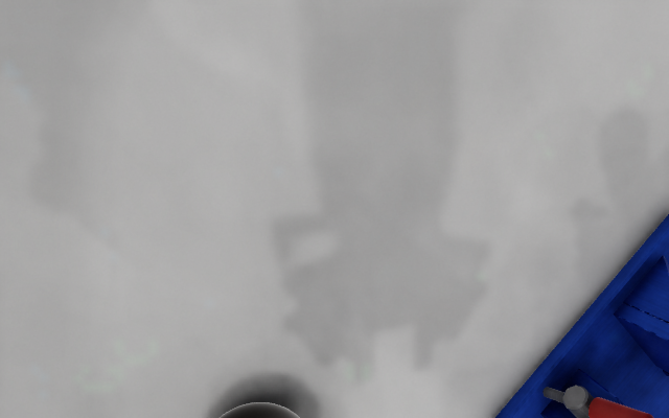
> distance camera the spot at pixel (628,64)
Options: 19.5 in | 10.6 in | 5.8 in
10.6 in
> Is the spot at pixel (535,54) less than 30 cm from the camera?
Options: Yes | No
Yes
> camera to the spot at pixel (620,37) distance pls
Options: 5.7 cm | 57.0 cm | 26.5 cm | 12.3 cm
26.5 cm
